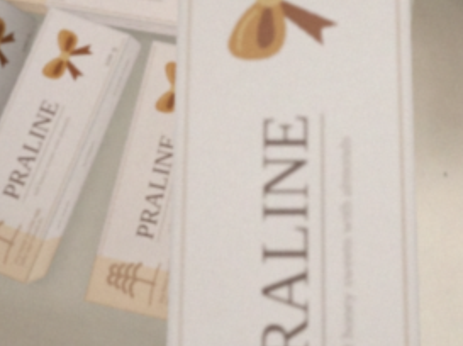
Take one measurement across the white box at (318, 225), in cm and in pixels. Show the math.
Physical span ≈ 5.2 cm
Edge pixels: (171, 225), (417, 225)
Span in the image = 417 - 171 = 246 px
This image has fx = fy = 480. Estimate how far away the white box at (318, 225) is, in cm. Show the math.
Depth = focal length × physical span / span in the image = 480 × 5.2 / 246 = 10.1 cm
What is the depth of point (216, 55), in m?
0.106
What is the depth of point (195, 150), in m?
0.103
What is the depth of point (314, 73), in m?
0.105
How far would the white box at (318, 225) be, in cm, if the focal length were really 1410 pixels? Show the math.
Depth = focal length × physical span / span in the image = 1410 × 5.2 / 246 = 29.8 cm
